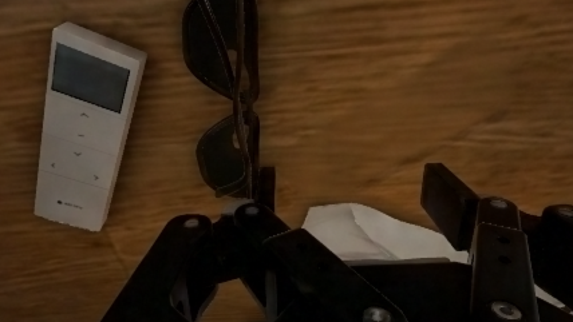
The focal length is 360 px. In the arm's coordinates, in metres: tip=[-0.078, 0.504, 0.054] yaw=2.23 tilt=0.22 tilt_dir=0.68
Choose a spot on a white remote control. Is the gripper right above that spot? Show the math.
White remote control: at (107, 98)
Where the gripper would land: (331, 119)
Gap right in the picture: about -0.121 m
Gap up in the picture: about 0.023 m
Picture right, in the arm's axes = (cos(yaw), sin(yaw)) = (cos(2.23), sin(2.23)) = (-0.612, 0.790)
Picture up, in the arm's axes = (-sin(yaw), cos(yaw)) = (-0.790, -0.612)
Move = gap right * picture right + gap up * picture up = -0.121 * (-0.612, 0.790) + 0.023 * (-0.790, -0.612) = (0.056, -0.110) m
New position = tip + move = (-0.078, 0.504) + (0.056, -0.110) = (-0.022, 0.394) m
Distance to move = sqrt(0.056^2 + (-0.110)^2) = 0.123 m
Lined up (within 0.02 m)? 0.123 >= 0.02, so no
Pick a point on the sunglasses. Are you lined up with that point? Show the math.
Sunglasses: at (204, 42)
Where the gripper would land: (331, 119)
Gap right in the picture: about -0.069 m
Gap up in the picture: about 0.048 m
Picture right, in the arm's axes = (cos(yaw), sin(yaw)) = (cos(2.23), sin(2.23)) = (-0.612, 0.790)
Picture up, in the arm's axes = (-sin(yaw), cos(yaw)) = (-0.790, -0.612)
Move = gap right * picture right + gap up * picture up = -0.069 * (-0.612, 0.790) + 0.048 * (-0.790, -0.612) = (0.004, -0.084) m
New position = tip + move = (-0.078, 0.504) + (0.004, -0.084) = (-0.074, 0.420) m
Distance to move = sqrt(0.004^2 + (-0.084)^2) = 0.084 m
Lined up (within 0.02 m)? 0.084 >= 0.02, so no
